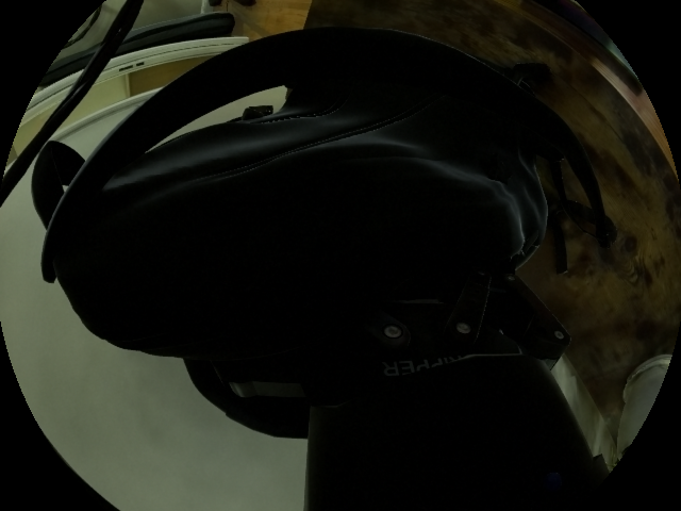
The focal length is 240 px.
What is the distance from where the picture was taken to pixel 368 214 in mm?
73

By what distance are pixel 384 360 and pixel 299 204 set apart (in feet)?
0.171

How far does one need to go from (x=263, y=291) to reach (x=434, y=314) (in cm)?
6.9

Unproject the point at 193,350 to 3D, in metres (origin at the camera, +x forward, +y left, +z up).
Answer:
(0.045, 0.034, -0.022)

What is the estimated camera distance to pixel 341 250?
0.061 metres

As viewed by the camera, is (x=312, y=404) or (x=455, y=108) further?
(x=455, y=108)

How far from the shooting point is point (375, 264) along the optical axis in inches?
2.78

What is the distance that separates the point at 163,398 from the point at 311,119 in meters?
0.311

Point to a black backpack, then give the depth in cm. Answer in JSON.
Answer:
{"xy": [236, 240], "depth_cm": 4.7}

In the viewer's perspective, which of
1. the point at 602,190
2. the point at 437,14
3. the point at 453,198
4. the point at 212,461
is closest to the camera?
the point at 453,198

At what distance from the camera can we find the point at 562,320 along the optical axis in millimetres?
286

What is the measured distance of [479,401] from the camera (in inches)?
1.15

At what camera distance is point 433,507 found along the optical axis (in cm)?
1.7

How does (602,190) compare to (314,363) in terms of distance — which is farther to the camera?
(602,190)

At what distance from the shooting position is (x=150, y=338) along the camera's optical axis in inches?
1.42

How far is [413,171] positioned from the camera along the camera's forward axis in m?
0.104

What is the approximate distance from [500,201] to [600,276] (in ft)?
1.102

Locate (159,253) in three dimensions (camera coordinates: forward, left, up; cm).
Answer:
(3.6, 3.4, 0.0)
